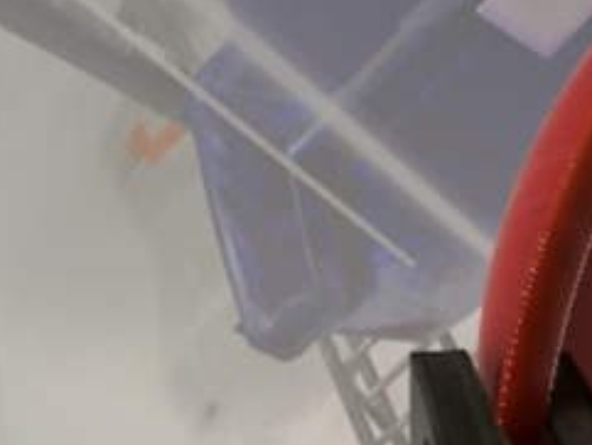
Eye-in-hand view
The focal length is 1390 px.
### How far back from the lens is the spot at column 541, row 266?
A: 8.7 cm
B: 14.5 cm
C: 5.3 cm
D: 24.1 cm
B: 14.5 cm

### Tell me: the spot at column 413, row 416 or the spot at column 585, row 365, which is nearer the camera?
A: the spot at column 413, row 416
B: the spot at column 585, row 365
A: the spot at column 413, row 416

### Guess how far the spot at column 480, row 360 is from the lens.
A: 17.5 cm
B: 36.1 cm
A: 17.5 cm

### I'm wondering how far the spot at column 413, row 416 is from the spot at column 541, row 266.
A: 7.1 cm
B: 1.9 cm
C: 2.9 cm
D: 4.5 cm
C: 2.9 cm

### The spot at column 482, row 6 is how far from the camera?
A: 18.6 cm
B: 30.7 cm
B: 30.7 cm

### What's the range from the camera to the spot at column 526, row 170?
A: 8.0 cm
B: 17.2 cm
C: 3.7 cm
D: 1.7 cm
B: 17.2 cm

